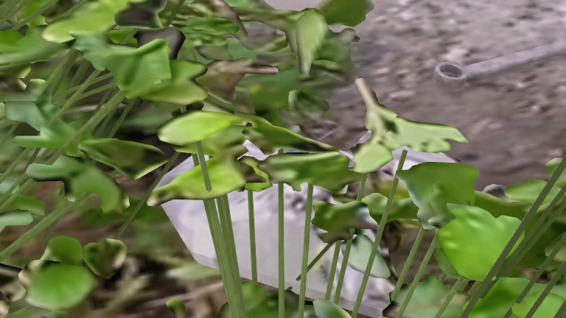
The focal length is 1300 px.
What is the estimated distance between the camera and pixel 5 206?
17.18 inches

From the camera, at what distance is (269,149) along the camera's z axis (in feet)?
1.36

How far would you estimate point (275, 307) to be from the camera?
0.43m

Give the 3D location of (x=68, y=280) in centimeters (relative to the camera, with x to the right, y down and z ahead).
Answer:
(-6.7, 3.8, 40.9)

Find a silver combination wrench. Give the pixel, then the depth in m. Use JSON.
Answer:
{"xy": [518, 57], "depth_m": 0.654}

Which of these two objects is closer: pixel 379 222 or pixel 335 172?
pixel 335 172

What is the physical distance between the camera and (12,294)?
16.57 inches

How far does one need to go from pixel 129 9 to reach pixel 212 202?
82mm

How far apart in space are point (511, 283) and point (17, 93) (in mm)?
186

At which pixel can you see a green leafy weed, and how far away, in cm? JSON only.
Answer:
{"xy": [154, 54], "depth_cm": 42.8}

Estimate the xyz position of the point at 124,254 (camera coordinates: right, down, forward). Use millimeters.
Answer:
(-51, 31, 418)

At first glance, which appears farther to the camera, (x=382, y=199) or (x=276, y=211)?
(x=276, y=211)

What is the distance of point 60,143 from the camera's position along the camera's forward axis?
1.422 feet

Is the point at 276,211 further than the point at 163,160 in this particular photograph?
Yes

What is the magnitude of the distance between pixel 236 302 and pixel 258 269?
0.465 feet

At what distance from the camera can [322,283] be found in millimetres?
534

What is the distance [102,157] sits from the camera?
1.377 feet

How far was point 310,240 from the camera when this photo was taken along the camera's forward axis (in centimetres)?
54.2
